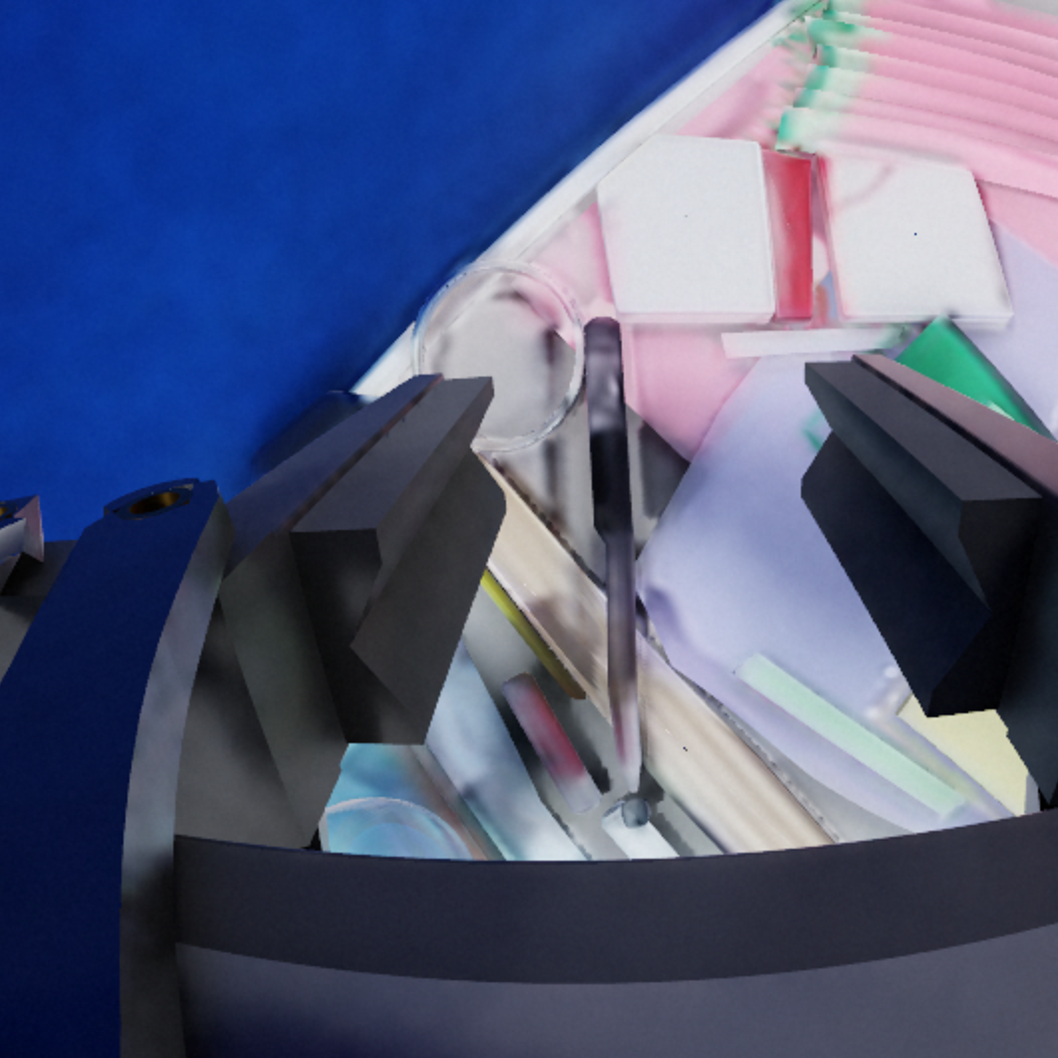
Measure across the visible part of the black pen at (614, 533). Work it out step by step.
Real span ≈ 13.5 cm
Opposite edges: (600, 316), (631, 790)
Span in pixels = √((631 - 600)² + (790 - 316)²) = 475 px
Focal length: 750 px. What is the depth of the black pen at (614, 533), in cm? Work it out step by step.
Depth = focal length · real span / span in pixels = 750 · 13.5 / 475 = 21.3 cm
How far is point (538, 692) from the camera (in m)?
0.205
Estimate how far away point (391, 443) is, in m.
0.076
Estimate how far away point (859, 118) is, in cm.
21.2
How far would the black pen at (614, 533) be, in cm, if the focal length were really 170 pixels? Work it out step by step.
Depth = focal length · real span / span in pixels = 170 · 13.5 / 475 = 4.8 cm
